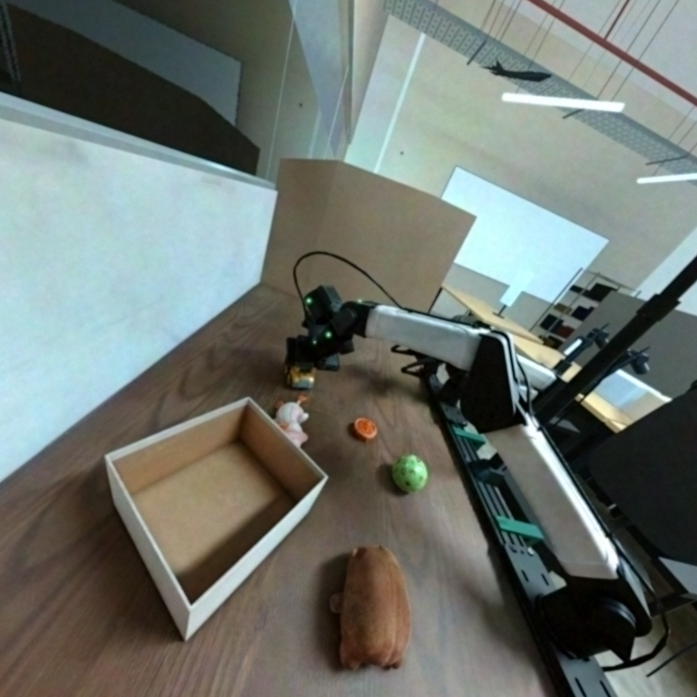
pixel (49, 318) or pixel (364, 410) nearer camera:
pixel (49, 318)
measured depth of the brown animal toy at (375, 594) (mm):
264
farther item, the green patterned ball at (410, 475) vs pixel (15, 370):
green patterned ball at (410, 475)
